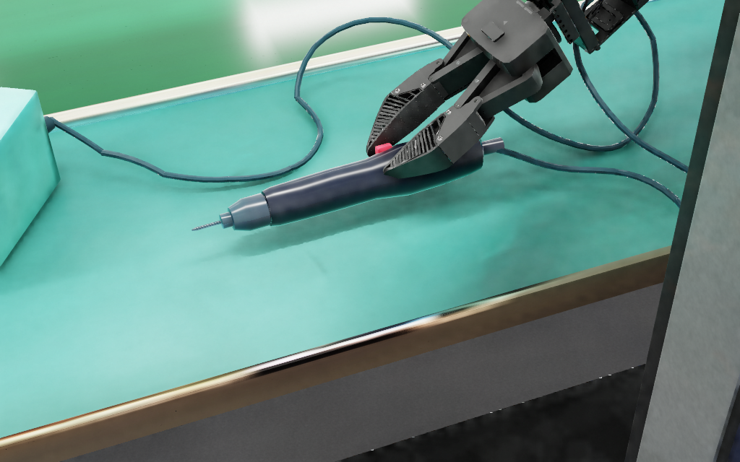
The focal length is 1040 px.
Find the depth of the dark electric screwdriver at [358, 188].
838 millimeters
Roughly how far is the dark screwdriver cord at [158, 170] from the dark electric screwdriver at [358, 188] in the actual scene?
183 millimeters
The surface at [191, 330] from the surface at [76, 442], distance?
115 millimeters
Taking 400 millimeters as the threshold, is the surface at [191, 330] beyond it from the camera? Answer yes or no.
yes
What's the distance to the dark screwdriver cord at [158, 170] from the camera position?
894 millimeters
